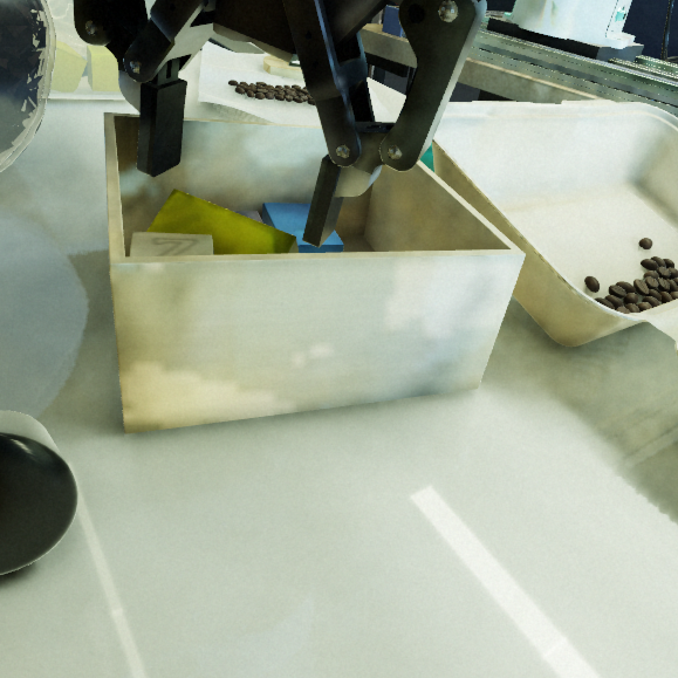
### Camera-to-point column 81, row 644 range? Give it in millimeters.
140

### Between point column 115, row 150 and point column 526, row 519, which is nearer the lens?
point column 526, row 519

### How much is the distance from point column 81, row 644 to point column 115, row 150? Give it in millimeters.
161

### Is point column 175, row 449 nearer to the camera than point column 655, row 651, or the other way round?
point column 655, row 651

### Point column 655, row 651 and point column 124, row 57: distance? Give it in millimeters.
258

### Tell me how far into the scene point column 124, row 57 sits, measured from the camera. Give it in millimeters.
218

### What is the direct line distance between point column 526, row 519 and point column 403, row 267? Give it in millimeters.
89

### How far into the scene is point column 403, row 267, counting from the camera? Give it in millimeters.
184

